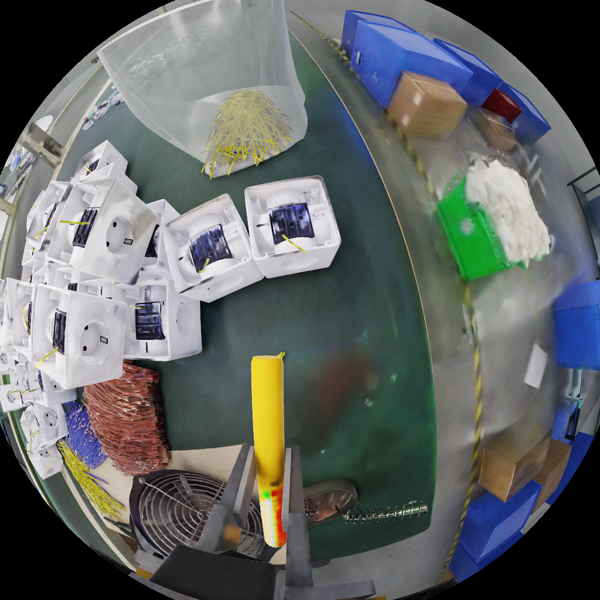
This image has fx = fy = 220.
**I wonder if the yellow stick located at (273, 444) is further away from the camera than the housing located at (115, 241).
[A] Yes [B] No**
B

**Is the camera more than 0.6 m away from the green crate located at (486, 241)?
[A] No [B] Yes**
B

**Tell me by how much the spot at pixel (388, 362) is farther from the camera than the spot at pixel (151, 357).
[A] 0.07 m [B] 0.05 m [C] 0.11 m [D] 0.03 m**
A

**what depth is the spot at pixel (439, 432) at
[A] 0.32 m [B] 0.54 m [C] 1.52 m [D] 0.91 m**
D

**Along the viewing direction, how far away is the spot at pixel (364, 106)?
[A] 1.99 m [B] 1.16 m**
B

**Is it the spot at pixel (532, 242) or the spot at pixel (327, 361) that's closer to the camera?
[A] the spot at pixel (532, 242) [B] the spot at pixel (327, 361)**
B

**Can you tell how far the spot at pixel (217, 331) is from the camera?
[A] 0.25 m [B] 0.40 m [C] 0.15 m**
A

